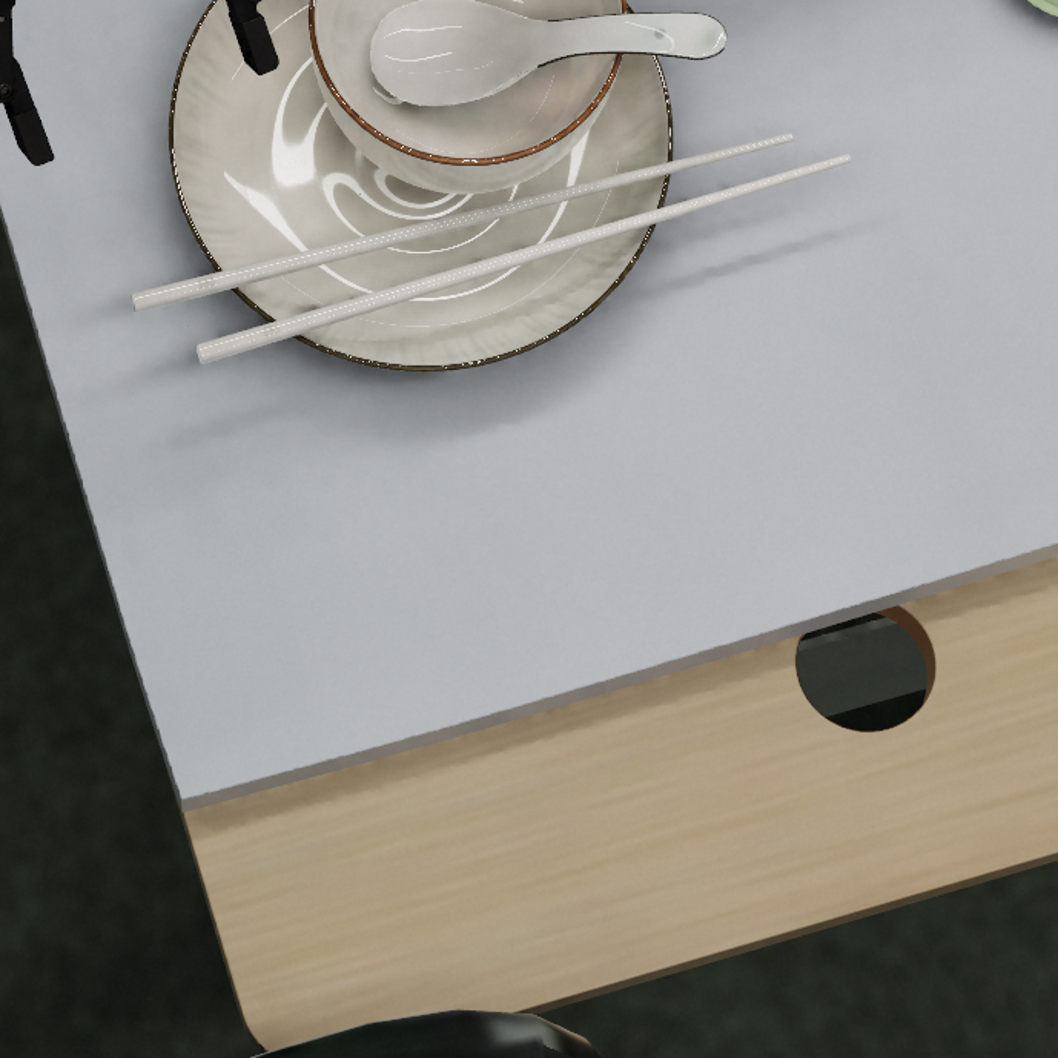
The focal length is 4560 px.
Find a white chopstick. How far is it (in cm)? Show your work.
Position in the image: (243, 340)
Edges: (198, 354), (850, 159)
Span in pixels = sqrt((850 - 198)**2 + (354 - 159)**2) = 681 px
Real span ~ 24.4 cm
Depth = focal length * real span / span in pixels = 4560 * 24.4 / 681 = 163.4 cm
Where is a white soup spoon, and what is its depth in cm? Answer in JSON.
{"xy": [419, 49], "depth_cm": 165.3}
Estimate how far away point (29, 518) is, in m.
2.273
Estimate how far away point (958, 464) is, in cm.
162.9
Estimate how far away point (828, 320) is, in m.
1.645
